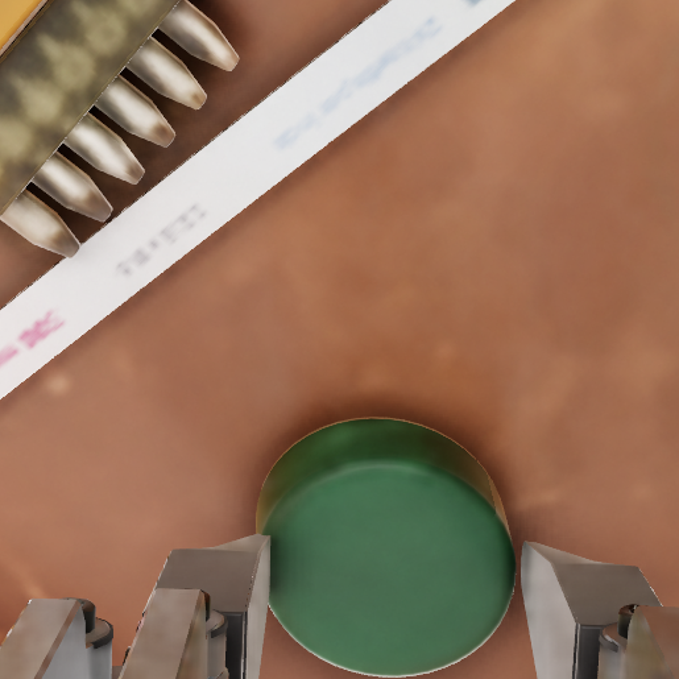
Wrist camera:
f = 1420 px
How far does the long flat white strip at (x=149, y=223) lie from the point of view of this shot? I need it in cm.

22.1 cm

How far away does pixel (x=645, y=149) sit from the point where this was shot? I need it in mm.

216 mm

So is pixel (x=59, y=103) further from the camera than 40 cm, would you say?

nope

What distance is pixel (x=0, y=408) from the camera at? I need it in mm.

237 mm

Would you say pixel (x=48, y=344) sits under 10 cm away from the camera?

nope

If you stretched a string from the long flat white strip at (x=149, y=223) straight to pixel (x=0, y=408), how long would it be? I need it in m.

0.042 m

